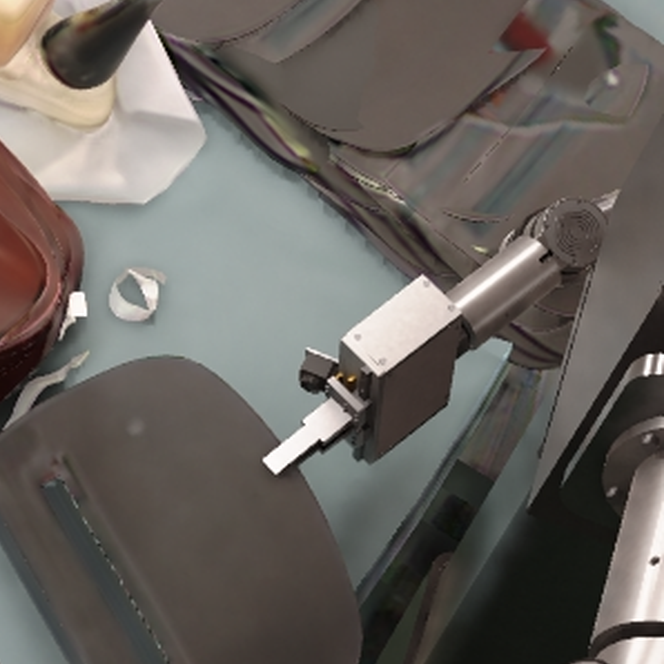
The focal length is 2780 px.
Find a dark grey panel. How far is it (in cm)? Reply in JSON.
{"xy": [270, 625], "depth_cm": 206.0}
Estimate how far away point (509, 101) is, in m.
2.41
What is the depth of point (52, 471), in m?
2.13
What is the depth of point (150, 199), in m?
2.35
